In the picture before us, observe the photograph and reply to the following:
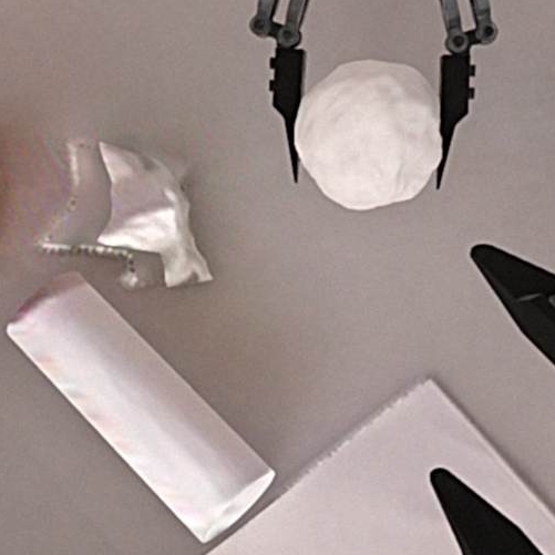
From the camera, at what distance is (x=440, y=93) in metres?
0.577

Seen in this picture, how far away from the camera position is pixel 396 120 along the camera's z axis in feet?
1.830

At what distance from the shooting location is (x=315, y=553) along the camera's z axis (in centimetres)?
56.4

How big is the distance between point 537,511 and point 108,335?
201mm

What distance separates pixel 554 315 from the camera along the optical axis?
0.355m

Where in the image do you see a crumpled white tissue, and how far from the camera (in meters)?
[157, 205], 0.626 meters

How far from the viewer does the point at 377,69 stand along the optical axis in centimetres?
56.8

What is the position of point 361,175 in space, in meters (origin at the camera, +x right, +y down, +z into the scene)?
(0.036, -0.044, 0.565)

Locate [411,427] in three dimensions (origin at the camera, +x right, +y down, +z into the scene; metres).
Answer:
(0.059, 0.066, 0.584)

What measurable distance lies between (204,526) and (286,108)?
184mm

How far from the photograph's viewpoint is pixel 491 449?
22.74 inches

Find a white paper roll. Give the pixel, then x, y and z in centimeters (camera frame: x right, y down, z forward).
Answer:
(162, 412), at (-4.9, 5.7, 56.5)

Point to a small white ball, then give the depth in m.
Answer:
(352,154), 0.562 m

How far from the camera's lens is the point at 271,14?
0.593 m

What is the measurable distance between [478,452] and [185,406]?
129 mm

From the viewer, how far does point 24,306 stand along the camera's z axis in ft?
1.939

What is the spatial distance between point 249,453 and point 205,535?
39 mm
